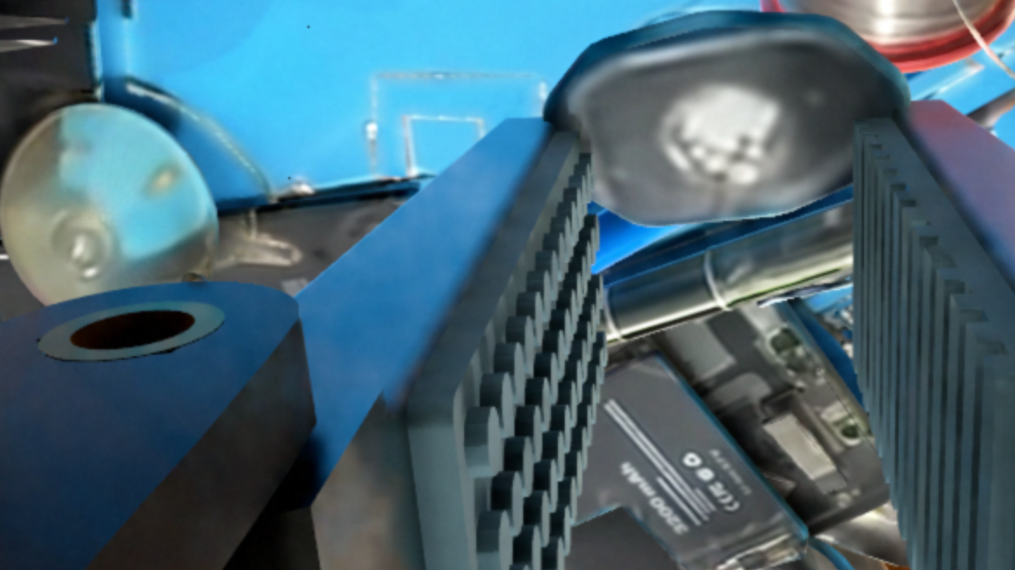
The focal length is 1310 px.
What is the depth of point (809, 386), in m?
0.272
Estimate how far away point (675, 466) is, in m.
0.278
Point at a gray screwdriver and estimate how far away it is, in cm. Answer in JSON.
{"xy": [630, 303], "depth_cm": 25.8}
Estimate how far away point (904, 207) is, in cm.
8.0
